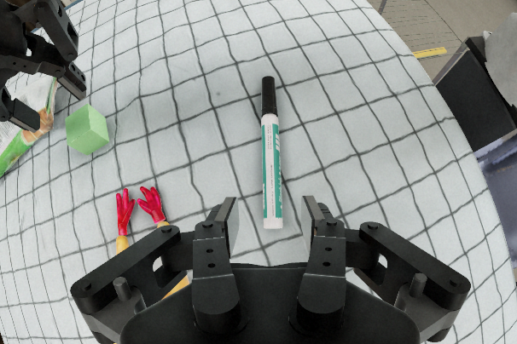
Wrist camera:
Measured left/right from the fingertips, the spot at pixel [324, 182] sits 50mm right.
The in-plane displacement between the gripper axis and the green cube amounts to 193mm left and 57mm up.
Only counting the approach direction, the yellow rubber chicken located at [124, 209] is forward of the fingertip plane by 55mm.
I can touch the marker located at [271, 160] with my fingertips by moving 1mm right, 18mm up and 72mm forward.
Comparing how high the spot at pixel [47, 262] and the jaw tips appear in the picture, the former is lower.
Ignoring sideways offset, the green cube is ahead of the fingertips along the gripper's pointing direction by 73mm.
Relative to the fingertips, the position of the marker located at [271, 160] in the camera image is higher.
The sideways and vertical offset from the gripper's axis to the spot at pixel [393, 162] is 123mm right and 14mm up.
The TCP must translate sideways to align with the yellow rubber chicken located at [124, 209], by 136mm left.
